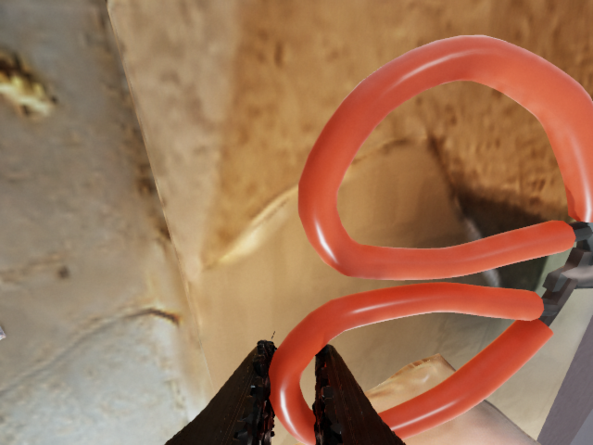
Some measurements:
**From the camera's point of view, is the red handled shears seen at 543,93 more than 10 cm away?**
No.

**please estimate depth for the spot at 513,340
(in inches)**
4.5 in.

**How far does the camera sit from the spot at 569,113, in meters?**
0.080 m.

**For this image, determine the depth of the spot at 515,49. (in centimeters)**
6.9 cm.

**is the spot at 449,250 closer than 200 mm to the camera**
Yes.

